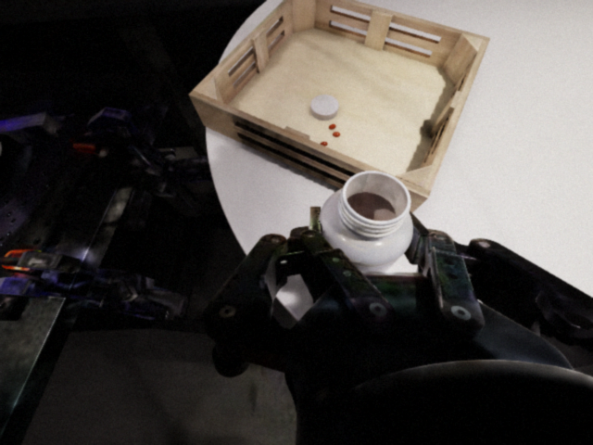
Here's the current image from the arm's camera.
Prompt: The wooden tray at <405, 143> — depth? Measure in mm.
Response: The wooden tray at <405, 143> sits about 309 mm away.

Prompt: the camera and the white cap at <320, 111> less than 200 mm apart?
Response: No

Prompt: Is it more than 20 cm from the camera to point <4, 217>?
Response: Yes

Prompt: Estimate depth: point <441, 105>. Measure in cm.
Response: Around 33.4 cm.

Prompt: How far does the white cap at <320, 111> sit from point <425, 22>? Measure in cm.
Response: The distance is about 20.1 cm.

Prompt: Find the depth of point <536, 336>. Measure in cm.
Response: It's roughly 7.1 cm from the lens.

